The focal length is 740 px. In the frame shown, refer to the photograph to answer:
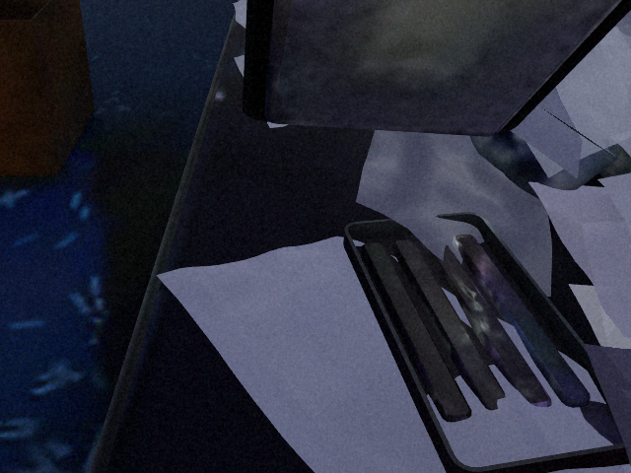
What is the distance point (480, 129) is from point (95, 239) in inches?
61.97

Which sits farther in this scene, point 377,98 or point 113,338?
point 113,338

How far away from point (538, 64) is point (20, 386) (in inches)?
50.27

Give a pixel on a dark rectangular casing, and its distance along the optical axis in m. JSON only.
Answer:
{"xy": [405, 285], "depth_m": 0.297}

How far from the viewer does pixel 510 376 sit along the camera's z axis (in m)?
0.249

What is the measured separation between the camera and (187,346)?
10.58 inches

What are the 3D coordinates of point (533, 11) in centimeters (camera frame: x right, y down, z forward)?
(3.6, -3.7, 12.0)

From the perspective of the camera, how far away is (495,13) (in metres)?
0.120

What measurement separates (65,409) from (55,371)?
10.0 centimetres

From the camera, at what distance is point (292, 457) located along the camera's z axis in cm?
22.6

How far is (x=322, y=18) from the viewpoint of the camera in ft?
0.403

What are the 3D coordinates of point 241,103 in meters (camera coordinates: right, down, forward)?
(-0.047, -0.083, 0.465)

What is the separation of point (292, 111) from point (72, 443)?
3.669ft

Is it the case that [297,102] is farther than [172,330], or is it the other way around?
[172,330]

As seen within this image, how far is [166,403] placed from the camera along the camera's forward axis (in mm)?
244

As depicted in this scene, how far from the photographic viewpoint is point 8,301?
1456 mm

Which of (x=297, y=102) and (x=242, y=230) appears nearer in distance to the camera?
(x=297, y=102)

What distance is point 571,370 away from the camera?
25.2 cm
